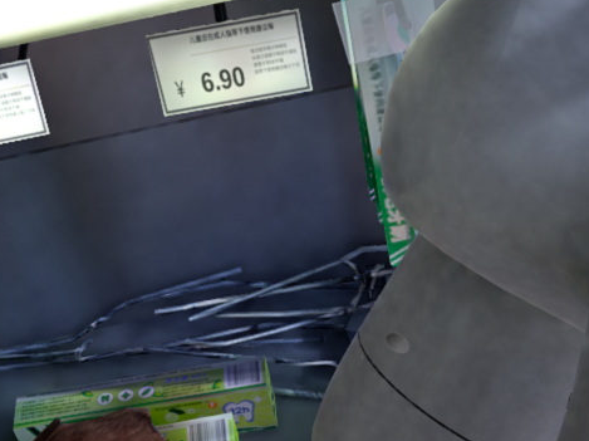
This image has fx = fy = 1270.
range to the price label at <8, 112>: 575 millimeters
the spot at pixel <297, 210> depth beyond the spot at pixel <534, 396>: 499 millimeters
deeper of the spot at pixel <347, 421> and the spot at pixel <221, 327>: the spot at pixel <221, 327>
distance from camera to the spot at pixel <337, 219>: 998 millimeters
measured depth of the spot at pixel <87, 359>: 992 millimeters
